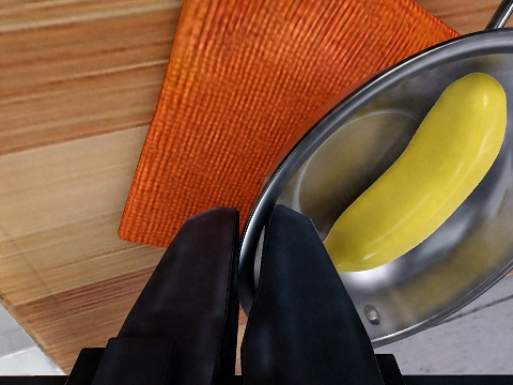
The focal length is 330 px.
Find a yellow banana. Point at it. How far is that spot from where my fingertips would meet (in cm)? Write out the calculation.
Where the fingertips would meet: at (251, 237), depth ≈ 8.7 cm
Yellow banana: at (452, 174), depth ≈ 8.4 cm
Forward = object depth − fingertip depth = 8.4 − 8.7 = -0.3 cm
Right of the fingertips ≈ 5.1 cm
Down from the fingertips ≈ -1.6 cm
Straight-line distance = √(forward² + right² + down²) = √((-0.3)² + 5.1² + (-1.6)²) = 5.4 cm
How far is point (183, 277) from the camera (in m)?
0.062
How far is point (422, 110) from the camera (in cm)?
9.7
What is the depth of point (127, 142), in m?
0.107
